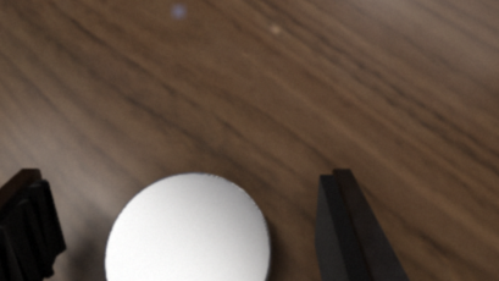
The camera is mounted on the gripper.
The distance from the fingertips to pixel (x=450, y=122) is 8 cm.
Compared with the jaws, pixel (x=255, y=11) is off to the right.
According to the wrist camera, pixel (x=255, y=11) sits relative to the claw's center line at 3 cm up.
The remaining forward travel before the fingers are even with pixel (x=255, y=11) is 7 cm.
